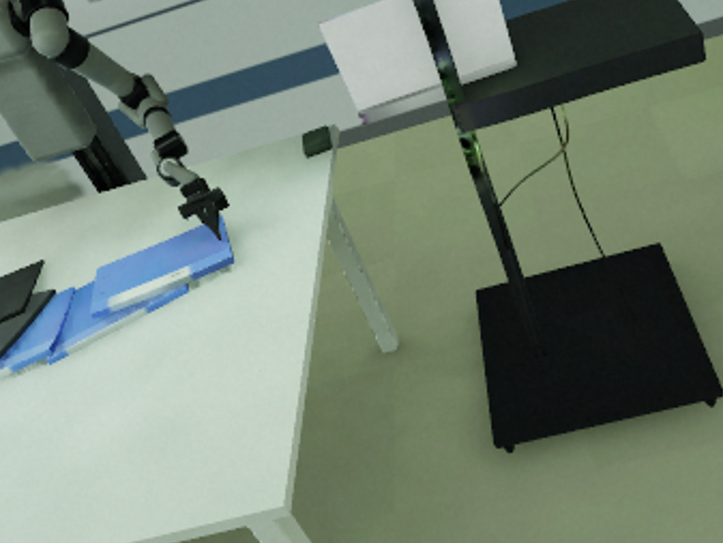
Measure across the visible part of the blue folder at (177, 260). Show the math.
Actual size ≈ 30.9 cm
Edges: (92, 296), (229, 239)
Size in pixels = √((229 - 92)² + (296 - 239)²) = 148 px
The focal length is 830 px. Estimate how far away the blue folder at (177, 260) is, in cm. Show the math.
Distance from the camera = focal length × actual size / size in pixels = 830 × 30.9 / 148 = 173.3 cm
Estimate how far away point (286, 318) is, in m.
1.593
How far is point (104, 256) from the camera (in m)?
1.995
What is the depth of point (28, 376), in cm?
169.8
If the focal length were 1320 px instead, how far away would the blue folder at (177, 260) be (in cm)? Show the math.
Distance from the camera = focal length × actual size / size in pixels = 1320 × 30.9 / 148 = 275.6 cm
